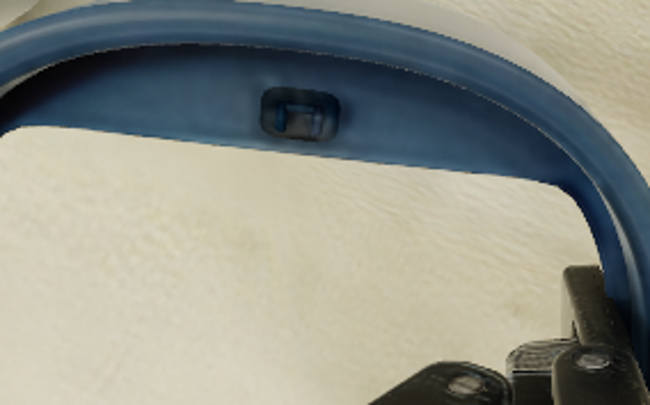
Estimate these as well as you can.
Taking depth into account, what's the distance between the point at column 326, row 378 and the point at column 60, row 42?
18.0 cm

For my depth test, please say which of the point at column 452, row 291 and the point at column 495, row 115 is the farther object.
the point at column 452, row 291

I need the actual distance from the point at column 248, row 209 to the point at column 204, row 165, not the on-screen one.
1.8 cm

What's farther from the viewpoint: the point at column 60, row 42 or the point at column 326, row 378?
the point at column 326, row 378

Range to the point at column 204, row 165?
27.1 cm

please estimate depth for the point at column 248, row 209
27.4 cm

